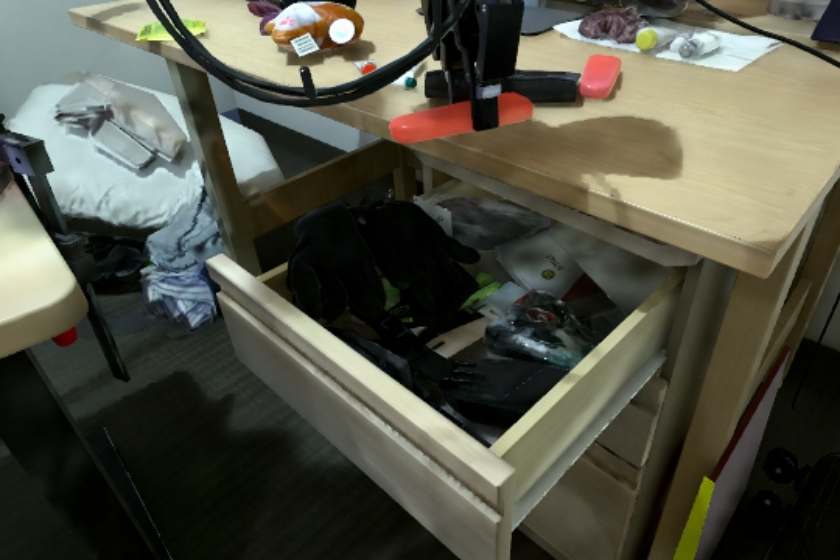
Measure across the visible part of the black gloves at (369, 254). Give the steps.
Actual size: about 19.2 cm
Edges: (288, 266), (458, 242)
Apparent size = sqrt((458 - 288)^2 + (266 - 242)^2) = 172 px
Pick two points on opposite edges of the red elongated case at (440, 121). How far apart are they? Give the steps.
Actual size: about 6.6 cm
Edges: (390, 132), (471, 115)
Apparent size = sqrt((471 - 390)^2 + (132 - 115)^2) = 83 px
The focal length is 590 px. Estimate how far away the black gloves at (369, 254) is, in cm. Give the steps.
Distance = focal length * actual size / apparent size = 590 * 19.2 / 172 = 65.9 cm
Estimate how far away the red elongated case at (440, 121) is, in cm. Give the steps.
Distance = focal length * actual size / apparent size = 590 * 6.6 / 83 = 46.9 cm
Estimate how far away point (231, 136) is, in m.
1.678
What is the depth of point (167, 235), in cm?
150.5
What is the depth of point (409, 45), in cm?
84.4
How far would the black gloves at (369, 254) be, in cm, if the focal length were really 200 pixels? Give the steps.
Distance = focal length * actual size / apparent size = 200 * 19.2 / 172 = 22.3 cm
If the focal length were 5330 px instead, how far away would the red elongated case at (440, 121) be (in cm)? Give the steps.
Distance = focal length * actual size / apparent size = 5330 * 6.6 / 83 = 423.8 cm
